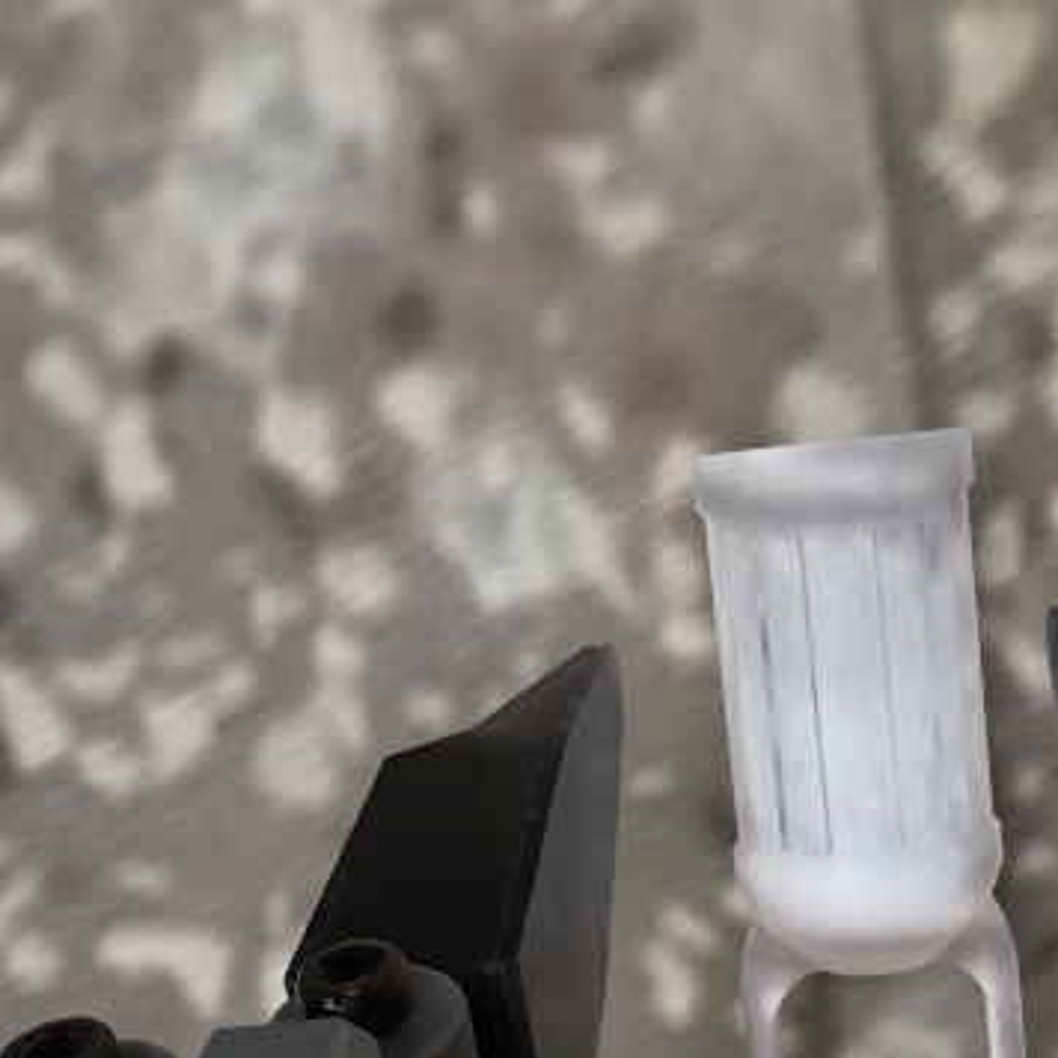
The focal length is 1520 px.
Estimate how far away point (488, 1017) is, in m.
0.081
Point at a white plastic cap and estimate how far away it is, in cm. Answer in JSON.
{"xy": [842, 756], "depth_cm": 14.1}
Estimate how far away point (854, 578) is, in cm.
13.8
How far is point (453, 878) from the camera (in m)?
0.088
